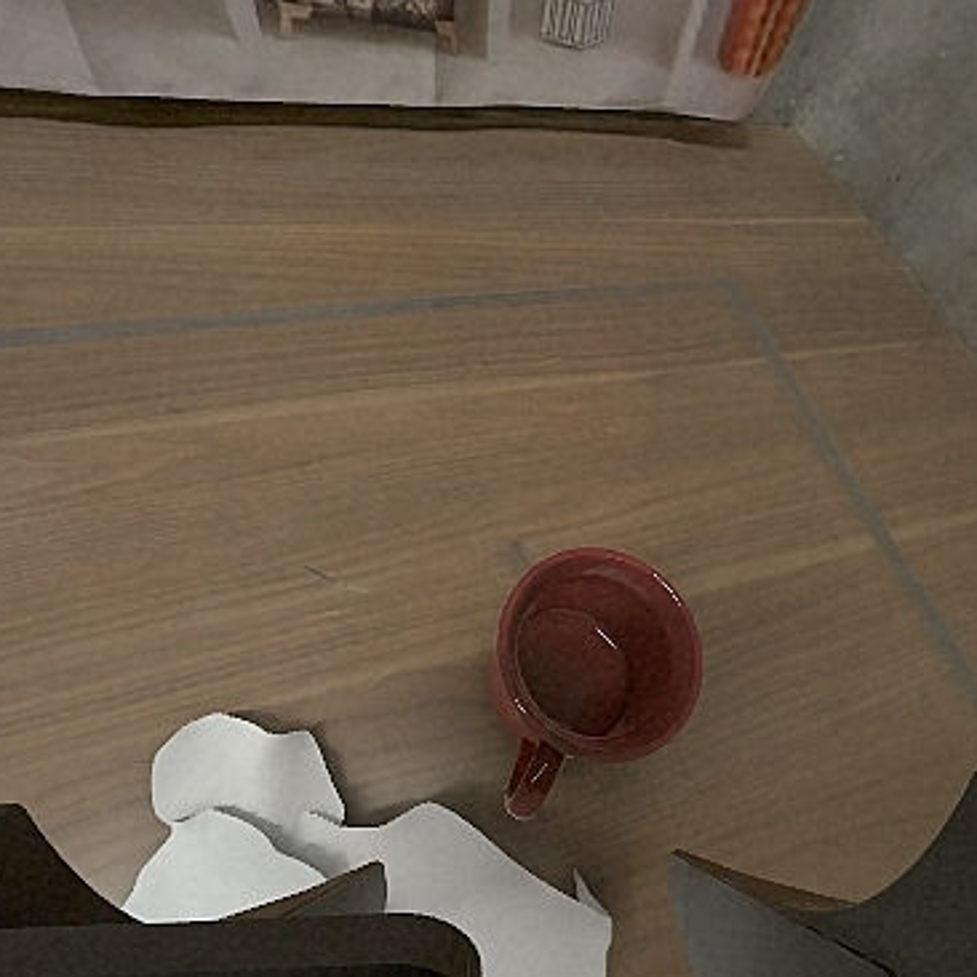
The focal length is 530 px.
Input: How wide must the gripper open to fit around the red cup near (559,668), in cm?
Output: 10.9 cm
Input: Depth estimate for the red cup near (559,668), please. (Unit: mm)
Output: 294 mm
